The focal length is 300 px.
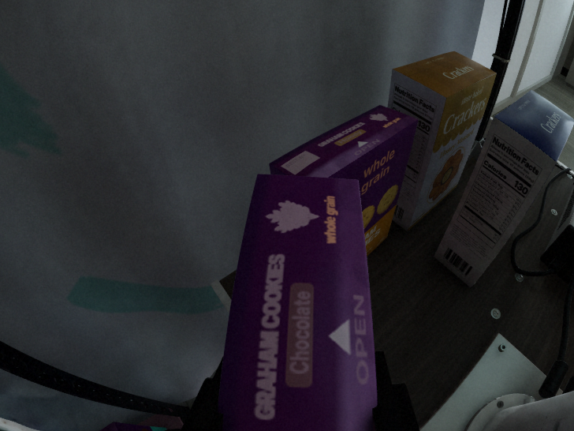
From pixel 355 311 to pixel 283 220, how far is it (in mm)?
43

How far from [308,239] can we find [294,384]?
4.9 centimetres

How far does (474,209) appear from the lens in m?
0.262

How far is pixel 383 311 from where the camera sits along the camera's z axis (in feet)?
1.043

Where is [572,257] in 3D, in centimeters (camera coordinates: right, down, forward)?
(38.3, 5.9, 26.4)

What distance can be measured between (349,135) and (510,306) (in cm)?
30.2

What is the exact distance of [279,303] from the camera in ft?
0.292

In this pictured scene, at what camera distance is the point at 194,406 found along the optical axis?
79 millimetres

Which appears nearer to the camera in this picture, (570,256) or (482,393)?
(482,393)

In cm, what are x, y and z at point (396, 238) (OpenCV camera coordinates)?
(14.8, 3.2, 38.0)

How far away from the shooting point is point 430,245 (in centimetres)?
36.5

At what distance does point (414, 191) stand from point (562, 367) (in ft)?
0.900

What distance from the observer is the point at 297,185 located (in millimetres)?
125

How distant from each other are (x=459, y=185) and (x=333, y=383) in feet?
1.512

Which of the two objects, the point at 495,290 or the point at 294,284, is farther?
the point at 495,290

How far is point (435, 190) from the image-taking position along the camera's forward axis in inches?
14.14

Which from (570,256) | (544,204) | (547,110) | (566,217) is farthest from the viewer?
(544,204)

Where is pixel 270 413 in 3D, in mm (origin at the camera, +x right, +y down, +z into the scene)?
(-6, 53, 68)

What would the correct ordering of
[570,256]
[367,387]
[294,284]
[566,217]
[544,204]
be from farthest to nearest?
[544,204] > [566,217] > [570,256] > [294,284] > [367,387]

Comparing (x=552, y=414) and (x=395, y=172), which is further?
(x=395, y=172)

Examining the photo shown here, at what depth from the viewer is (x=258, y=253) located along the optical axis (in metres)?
0.103

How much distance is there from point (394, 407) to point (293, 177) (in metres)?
0.098

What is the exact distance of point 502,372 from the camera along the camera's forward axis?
232mm
